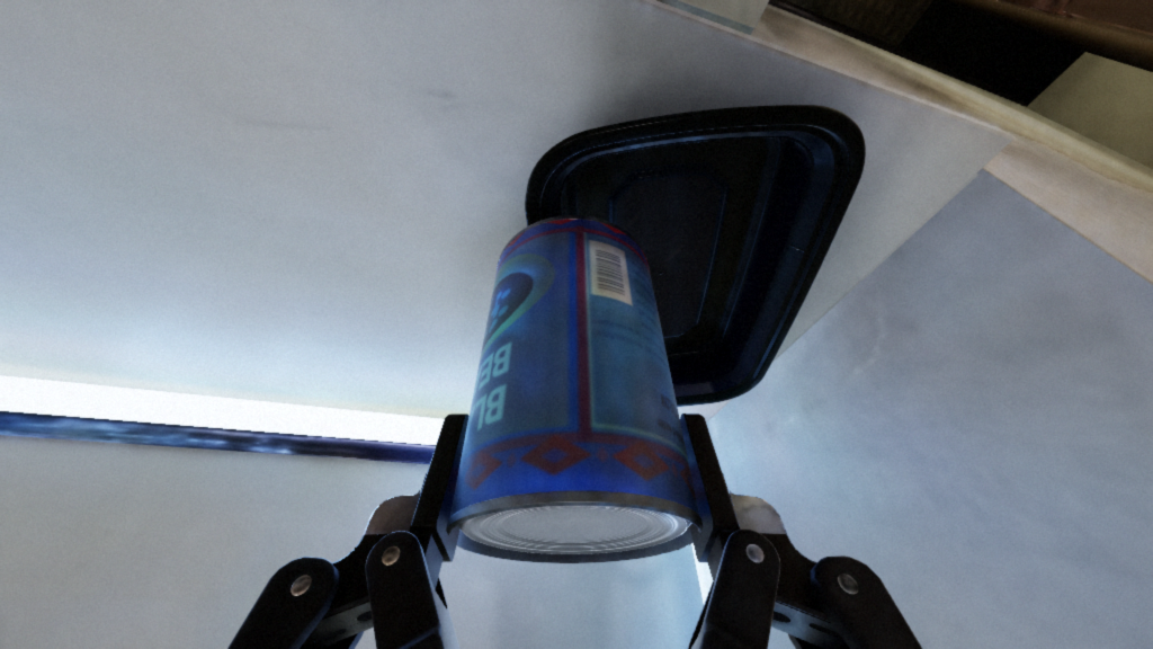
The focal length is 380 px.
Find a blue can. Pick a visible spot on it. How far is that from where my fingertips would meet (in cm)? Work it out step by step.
Where the fingertips would meet: at (574, 411), depth ≈ 13.8 cm
Blue can: at (596, 488), depth ≈ 8.7 cm
Ahead = object depth − fingertip depth = 8.7 − 13.8 = -5.1 cm
Right of the fingertips ≈ 0.5 cm
Down from the fingertips ≈ 0.6 cm
Distance = √(ahead² + right² + down²) = √((-5.1)² + 0.5² + 0.6²) = 5.2 cm
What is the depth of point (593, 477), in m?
0.09
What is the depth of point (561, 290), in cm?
13.0
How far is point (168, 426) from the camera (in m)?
0.33
